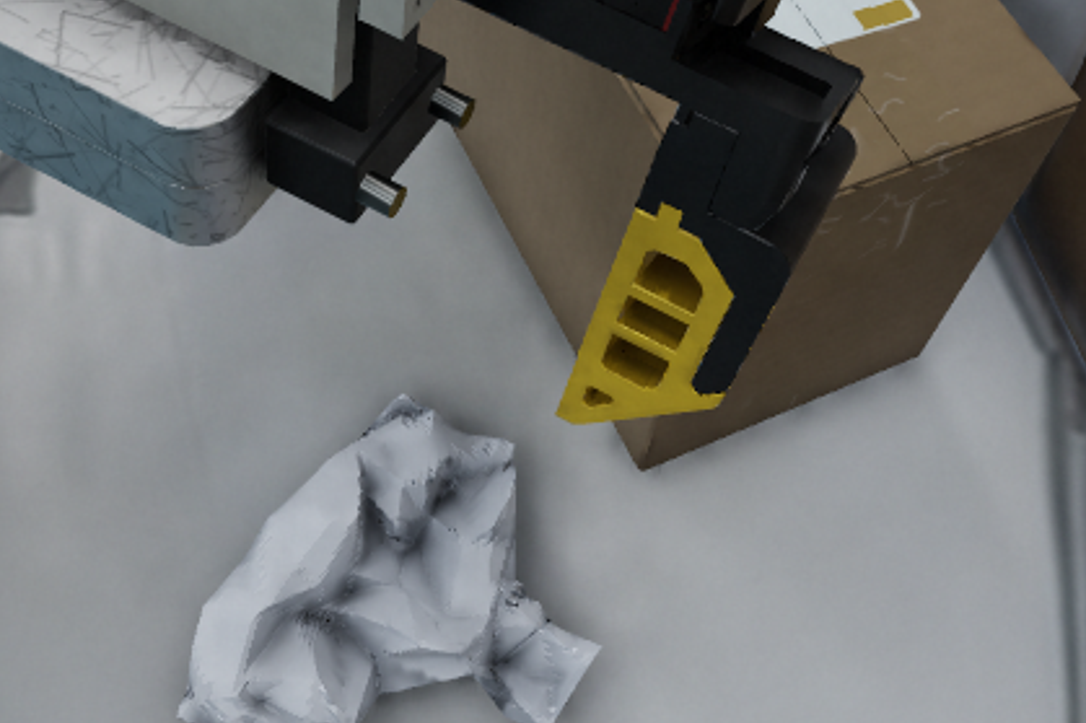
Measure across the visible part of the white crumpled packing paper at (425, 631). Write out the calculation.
Physical size ≈ 9.8 cm
Opposite edges: (262, 528), (557, 715)
Size in the image = √((557 − 262)² + (715 − 528)²) = 349 px
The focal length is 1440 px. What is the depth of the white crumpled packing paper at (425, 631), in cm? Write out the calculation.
Distance from the camera = focal length × physical size / size in the image = 1440 × 9.8 / 349 = 40.4 cm
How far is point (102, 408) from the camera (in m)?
0.457
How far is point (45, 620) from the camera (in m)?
0.418
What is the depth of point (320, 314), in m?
0.484
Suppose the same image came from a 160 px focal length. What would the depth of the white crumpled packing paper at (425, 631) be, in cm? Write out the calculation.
Distance from the camera = focal length × physical size / size in the image = 160 × 9.8 / 349 = 4.5 cm
